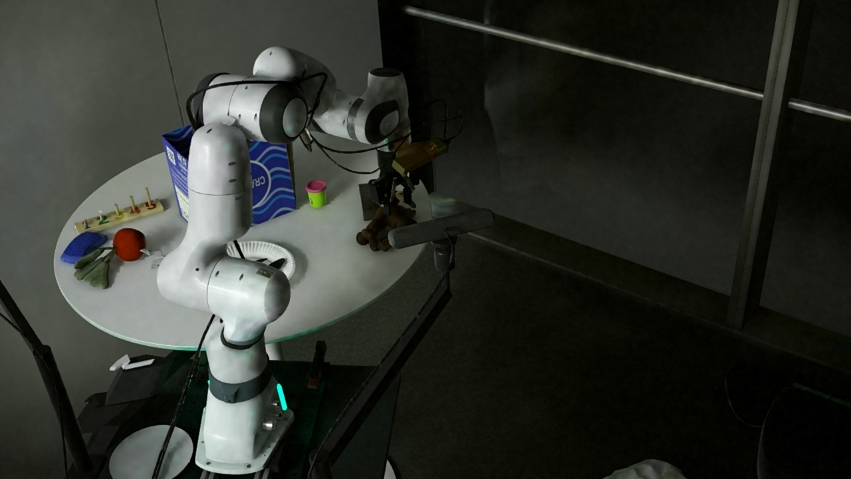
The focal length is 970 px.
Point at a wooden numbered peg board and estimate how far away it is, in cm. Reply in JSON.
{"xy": [136, 212], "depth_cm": 243.1}
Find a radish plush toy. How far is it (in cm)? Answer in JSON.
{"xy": [89, 271], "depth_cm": 223.0}
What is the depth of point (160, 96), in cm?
293.6
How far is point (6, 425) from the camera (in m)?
2.850
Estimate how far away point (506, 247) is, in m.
4.058
